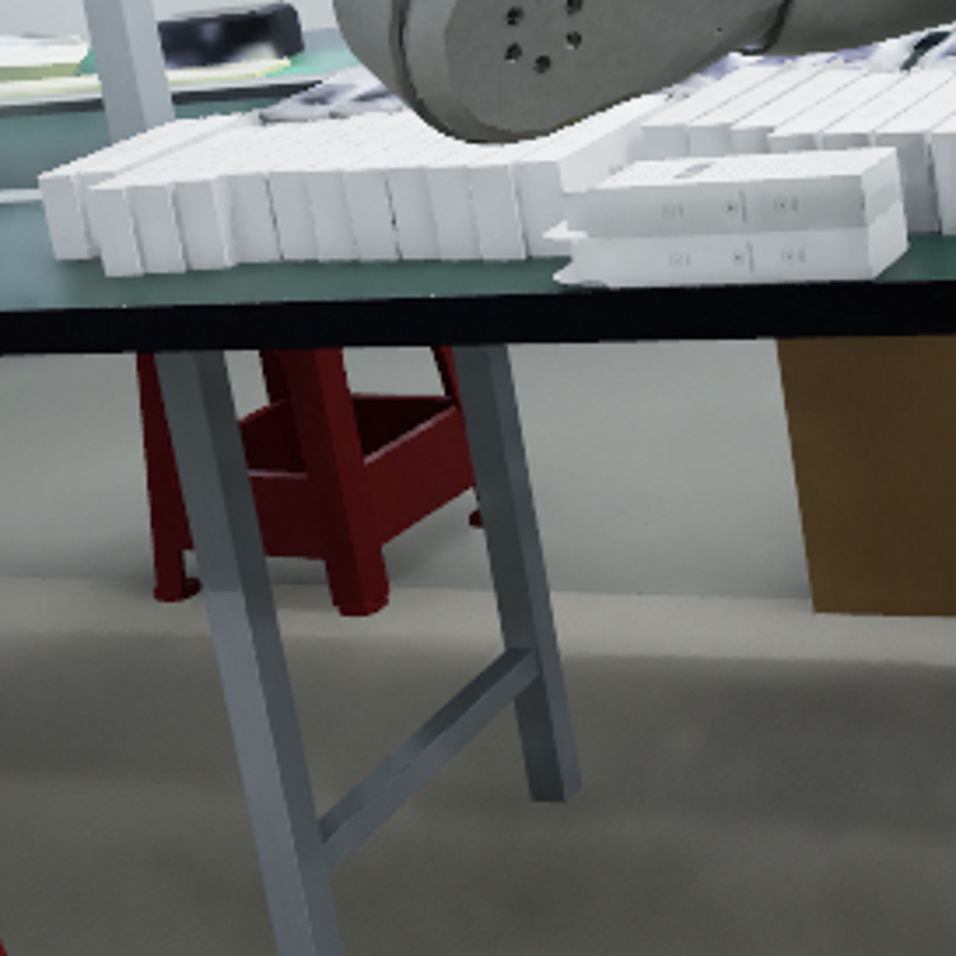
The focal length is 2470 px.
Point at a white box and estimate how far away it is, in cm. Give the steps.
Position in the image: (705, 183)
Opposite edges: (563, 205), (899, 186)
Apparent size = √((899 − 563)² + (205 − 186)²) = 337 px
True size ≈ 19.0 cm
Depth = focal length × true size / apparent size = 2470 × 19.0 / 337 = 139.3 cm
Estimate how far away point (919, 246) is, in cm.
138.7
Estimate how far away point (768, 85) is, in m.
1.610
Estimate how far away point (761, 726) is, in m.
2.584
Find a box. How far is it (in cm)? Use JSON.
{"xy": [449, 239], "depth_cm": 152.4}
